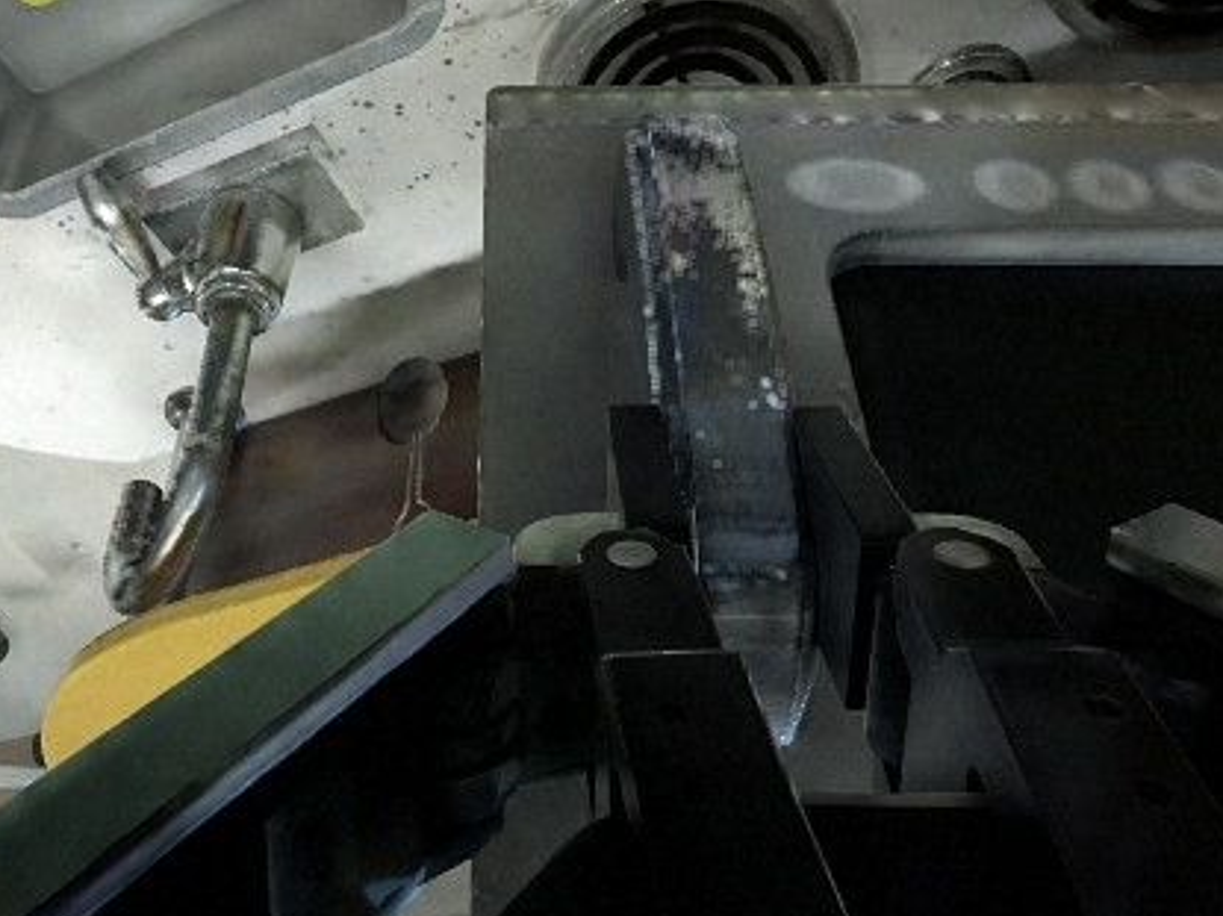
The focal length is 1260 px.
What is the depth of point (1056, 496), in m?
0.195
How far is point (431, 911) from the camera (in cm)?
44.2
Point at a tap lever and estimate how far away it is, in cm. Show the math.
Pixel: (95, 198)
Opposite edges: (93, 168), (178, 318)
Apparent span = √((178 − 93)² + (318 − 168)²) = 172 px
True span ≈ 7.5 cm
Distance from the camera = focal length × true span / apparent span = 1260 × 7.5 / 172 = 54.9 cm
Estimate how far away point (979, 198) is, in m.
0.230
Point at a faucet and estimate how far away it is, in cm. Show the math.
Pixel: (134, 569)
Opposite edges: (113, 609), (256, 324)
Apparent span = √((256 − 113)² + (609 − 324)²) = 319 px
True span ≈ 12.8 cm
Distance from the camera = focal length × true span / apparent span = 1260 × 12.8 / 319 = 50.6 cm
